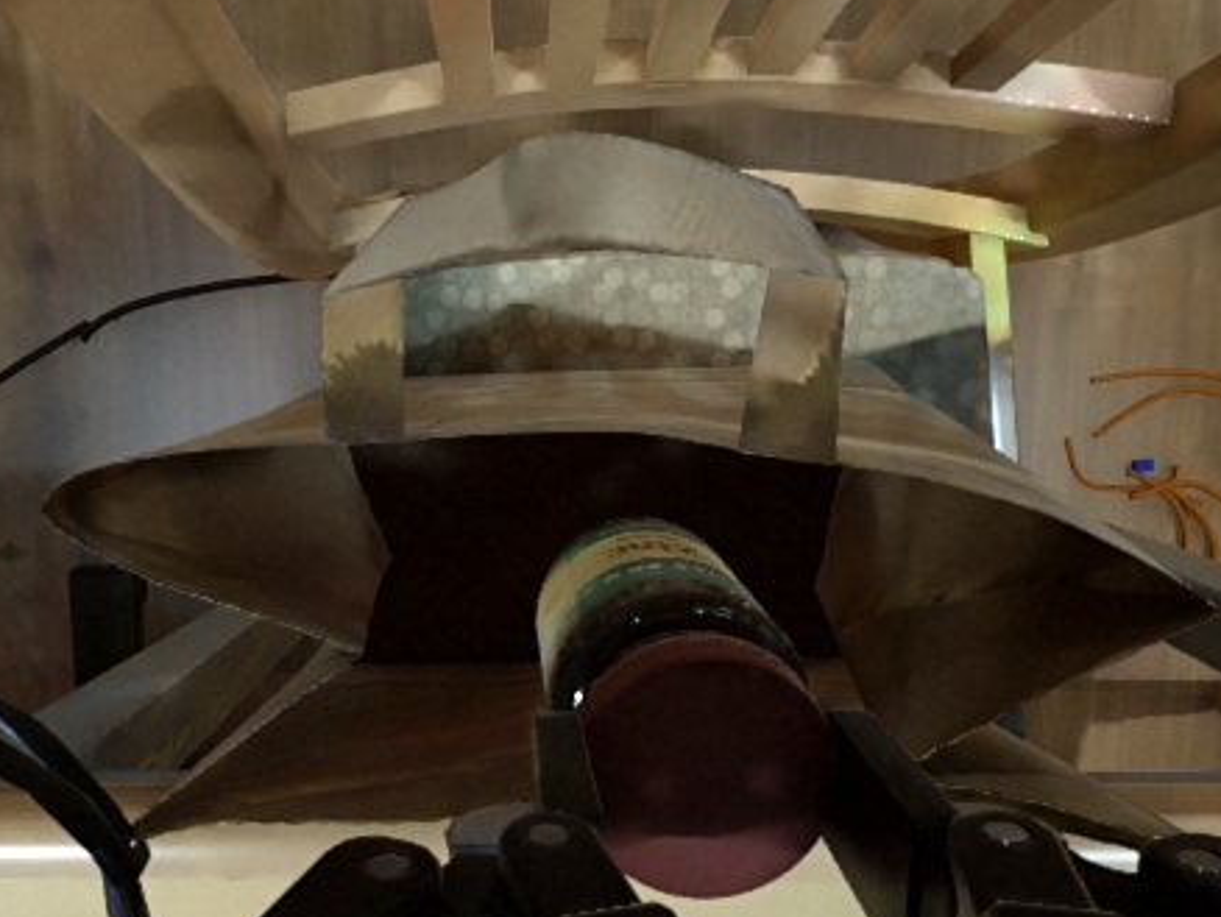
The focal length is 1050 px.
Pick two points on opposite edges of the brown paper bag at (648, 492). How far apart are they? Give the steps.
Actual size ≈ 28.0 cm
Endpoints: (48, 495), (1059, 491)
Size in the image = √((1059 − 48)² + (495 − 491)²) = 1011 px
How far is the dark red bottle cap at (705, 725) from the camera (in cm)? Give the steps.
Actual size ≈ 4.1 cm
Endpoints: (688, 634), (739, 894)
Size in the image = √((739 − 688)² + (894 − 634)²) = 265 px
Distance = focal length × actual size ÷ size in the image = 1050 × 4.1 ÷ 265 = 16.2 cm
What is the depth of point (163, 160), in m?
0.410
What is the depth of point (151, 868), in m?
0.348
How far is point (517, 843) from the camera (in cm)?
12.0
